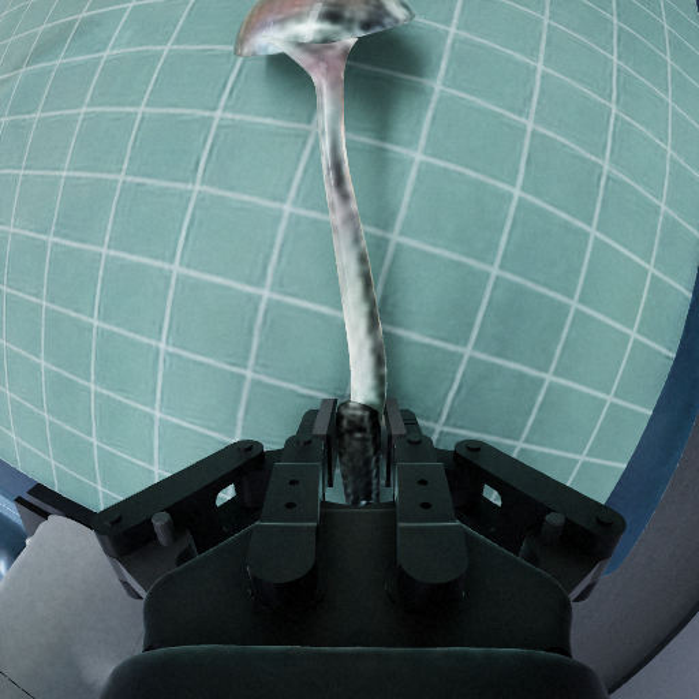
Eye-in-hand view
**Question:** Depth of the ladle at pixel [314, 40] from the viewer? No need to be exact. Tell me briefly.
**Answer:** 8 cm.

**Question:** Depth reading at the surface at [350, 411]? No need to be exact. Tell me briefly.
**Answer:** Around 13 cm.

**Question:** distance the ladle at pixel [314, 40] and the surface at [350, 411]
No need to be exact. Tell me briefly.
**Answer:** Just about 13 cm.

